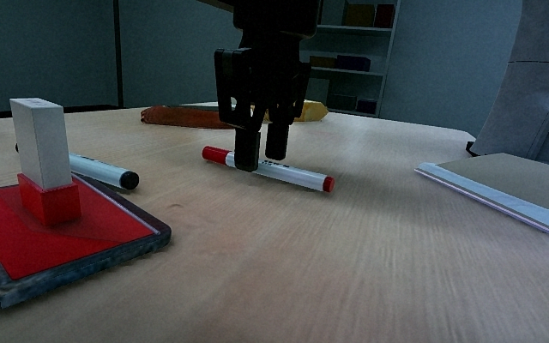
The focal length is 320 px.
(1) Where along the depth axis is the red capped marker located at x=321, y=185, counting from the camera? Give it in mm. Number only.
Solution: 289
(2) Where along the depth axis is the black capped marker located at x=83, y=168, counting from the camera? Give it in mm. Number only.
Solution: 262
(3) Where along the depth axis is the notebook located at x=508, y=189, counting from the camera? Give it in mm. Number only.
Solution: 324
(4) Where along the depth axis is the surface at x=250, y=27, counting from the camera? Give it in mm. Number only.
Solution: 256
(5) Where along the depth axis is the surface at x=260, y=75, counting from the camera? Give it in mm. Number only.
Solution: 269
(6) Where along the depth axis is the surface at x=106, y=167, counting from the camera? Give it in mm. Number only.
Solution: 255
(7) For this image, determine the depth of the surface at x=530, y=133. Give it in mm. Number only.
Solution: 433
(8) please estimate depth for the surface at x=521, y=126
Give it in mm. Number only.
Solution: 443
